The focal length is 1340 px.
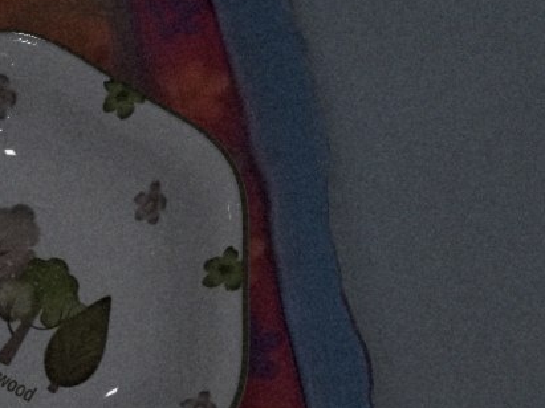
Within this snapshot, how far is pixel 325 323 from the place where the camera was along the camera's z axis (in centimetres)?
53.5

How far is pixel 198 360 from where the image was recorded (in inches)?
19.18

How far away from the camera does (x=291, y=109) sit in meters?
0.576

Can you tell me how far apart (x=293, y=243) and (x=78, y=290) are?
0.301ft

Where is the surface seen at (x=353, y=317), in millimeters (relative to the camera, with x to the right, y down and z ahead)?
(32, 45, 538)

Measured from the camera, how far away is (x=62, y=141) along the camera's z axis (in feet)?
1.740

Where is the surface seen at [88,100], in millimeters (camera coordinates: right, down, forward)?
(-72, -41, 522)

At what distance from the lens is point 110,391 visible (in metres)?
0.495

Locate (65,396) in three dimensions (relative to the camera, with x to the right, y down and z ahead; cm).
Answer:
(-7.6, 7.1, 49.1)

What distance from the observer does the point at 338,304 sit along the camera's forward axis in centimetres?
54.0

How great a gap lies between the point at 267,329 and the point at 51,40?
142 millimetres

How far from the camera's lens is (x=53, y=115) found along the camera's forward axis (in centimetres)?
52.8

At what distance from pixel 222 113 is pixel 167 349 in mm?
115

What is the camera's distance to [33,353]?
0.497 metres

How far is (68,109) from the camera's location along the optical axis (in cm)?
52.5
